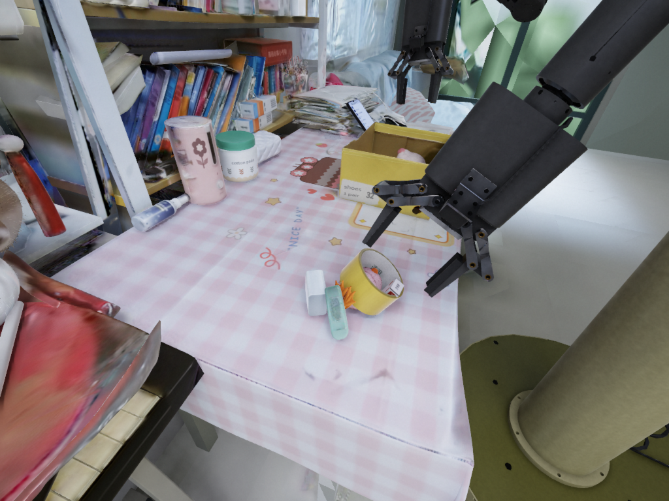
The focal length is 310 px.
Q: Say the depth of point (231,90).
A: Approximately 869 mm.
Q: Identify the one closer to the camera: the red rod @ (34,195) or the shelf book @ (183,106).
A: Closer: the red rod
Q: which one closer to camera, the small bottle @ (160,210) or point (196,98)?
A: That would be the small bottle @ (160,210).
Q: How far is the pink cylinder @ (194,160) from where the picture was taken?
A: Close to 597 mm.
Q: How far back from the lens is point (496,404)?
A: Approximately 722 mm.
